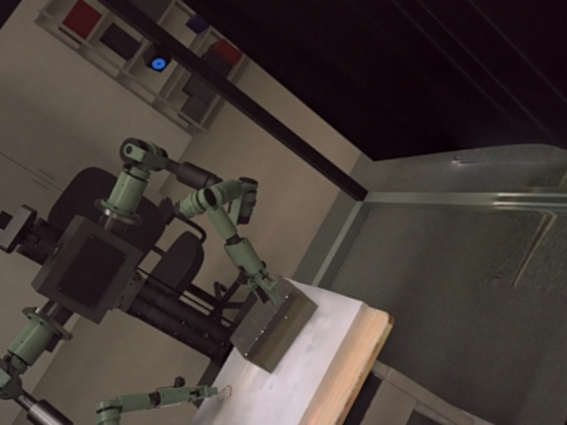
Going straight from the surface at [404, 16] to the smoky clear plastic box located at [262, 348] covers 113 centimeters.
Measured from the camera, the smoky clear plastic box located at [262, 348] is 172 centimeters away.
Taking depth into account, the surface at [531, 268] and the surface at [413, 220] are 72 centimeters apart.
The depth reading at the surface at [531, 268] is 211 centimeters.
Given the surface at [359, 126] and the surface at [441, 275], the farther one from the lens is the surface at [359, 126].
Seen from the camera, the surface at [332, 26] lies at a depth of 225 centimeters.
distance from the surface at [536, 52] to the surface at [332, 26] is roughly 79 centimeters
